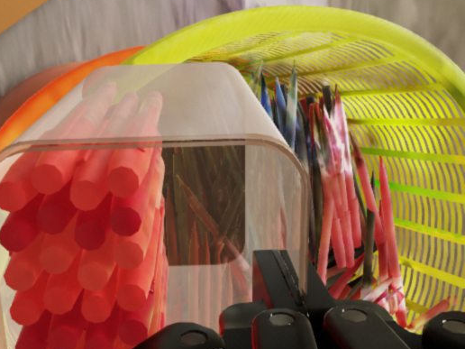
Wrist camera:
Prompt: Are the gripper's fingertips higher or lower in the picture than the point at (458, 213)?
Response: The gripper's fingertips are lower in the picture.

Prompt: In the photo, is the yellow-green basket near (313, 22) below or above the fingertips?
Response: The yellow-green basket near (313, 22) appears above the fingertips in the photo.

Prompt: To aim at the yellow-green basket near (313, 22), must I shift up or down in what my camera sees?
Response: Up in the wrist-cam view.

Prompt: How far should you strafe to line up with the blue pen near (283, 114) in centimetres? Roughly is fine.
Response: From here, 6 cm to the right.

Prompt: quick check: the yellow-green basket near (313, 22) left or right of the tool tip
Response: Right, I think.

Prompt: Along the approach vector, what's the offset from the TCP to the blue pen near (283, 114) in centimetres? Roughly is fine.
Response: Estimated 31 cm.

